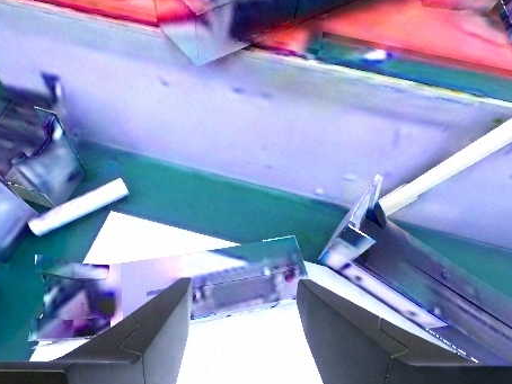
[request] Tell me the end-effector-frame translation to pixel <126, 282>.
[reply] left by 0.070 m, down by 0.031 m, forward by 0.062 m
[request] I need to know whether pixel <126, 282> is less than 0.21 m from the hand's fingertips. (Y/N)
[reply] Y
